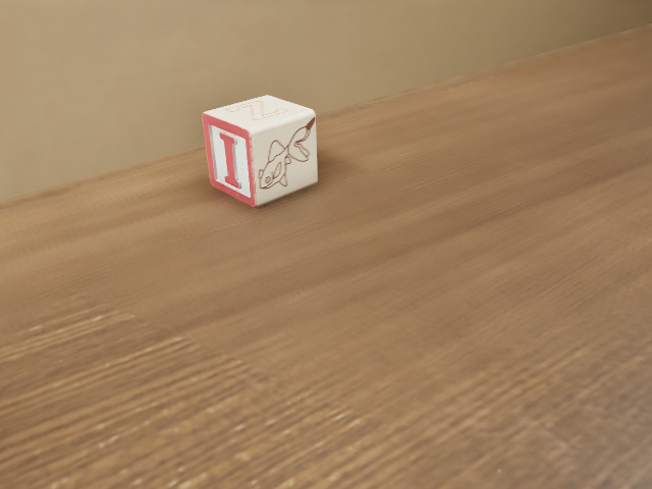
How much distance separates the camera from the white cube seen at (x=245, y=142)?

21.3 centimeters

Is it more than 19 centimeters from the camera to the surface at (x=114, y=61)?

yes

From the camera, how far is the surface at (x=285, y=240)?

20.2 centimeters

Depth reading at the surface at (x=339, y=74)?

31.6 centimeters

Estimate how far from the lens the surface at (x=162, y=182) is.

24.6 centimeters

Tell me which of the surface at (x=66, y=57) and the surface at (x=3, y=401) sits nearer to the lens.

the surface at (x=3, y=401)

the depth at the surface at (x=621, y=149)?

26.2 centimeters

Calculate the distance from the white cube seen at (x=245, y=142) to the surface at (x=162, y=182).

5.0 centimeters

